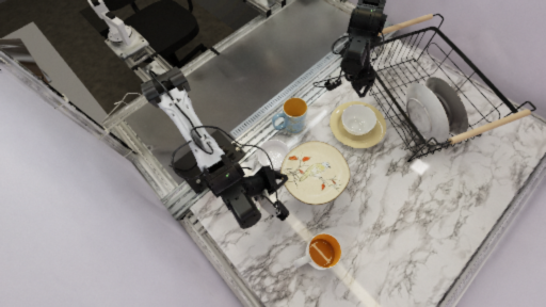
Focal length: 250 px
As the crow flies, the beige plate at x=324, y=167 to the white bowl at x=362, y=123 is 11.3 inches.
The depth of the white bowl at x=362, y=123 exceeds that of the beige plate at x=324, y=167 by 6.8 inches.
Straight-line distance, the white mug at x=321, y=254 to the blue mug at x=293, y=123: 16.8 inches.
